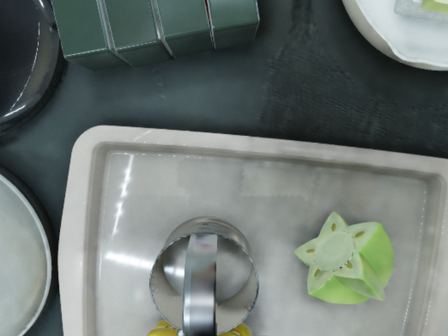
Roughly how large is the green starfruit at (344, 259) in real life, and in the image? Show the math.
True span: about 4.2 cm
Endpoints: (334, 303), (352, 225)
Apparent span = sqrt((352 - 334)^2 + (303 - 225)^2) = 80 px
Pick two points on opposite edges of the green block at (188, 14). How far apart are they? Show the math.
True span: about 2.1 cm
Endpoints: (160, 20), (207, 11)
Apparent span = sqrt((207 - 160)^2 + (20 - 11)^2) = 48 px
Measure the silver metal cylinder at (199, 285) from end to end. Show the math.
True span: about 6.0 cm
Endpoints: (169, 324), (242, 232)
Apparent span = sqrt((242 - 169)^2 + (324 - 232)^2) = 117 px
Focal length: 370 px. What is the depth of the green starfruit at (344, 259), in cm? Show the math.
Distance = focal length * true span / apparent span = 370 * 4.2 / 80 = 19.4 cm
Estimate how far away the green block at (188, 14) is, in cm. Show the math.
Distance = focal length * true span / apparent span = 370 * 2.1 / 48 = 16.2 cm
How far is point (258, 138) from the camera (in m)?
0.20
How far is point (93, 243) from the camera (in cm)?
21.3
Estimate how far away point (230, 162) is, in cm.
20.9
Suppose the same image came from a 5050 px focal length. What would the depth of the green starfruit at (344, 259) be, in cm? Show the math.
Distance = focal length * true span / apparent span = 5050 * 4.2 / 80 = 265.1 cm
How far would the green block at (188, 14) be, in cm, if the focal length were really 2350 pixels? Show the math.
Distance = focal length * true span / apparent span = 2350 * 2.1 / 48 = 102.8 cm
